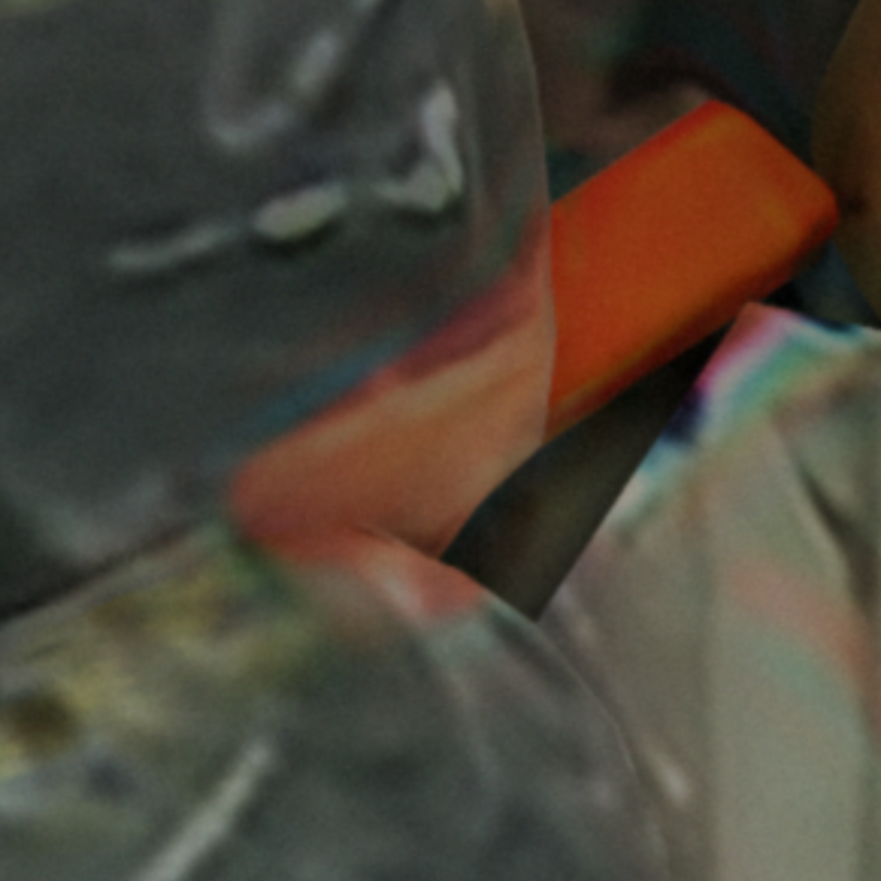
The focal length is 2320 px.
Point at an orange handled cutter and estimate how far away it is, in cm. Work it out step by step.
Position in the image: (637, 255)
Endpoints: (593, 178), (701, 338)
Size in the image = √((701 - 593)² + (338 - 178)²) = 193 px
Physical size ≈ 2.2 cm
Depth = focal length × physical size / size in the image = 2320 × 2.2 / 193 = 26.4 cm
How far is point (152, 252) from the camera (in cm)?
19.5
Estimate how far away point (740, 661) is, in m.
0.23
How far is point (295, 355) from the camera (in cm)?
21.4
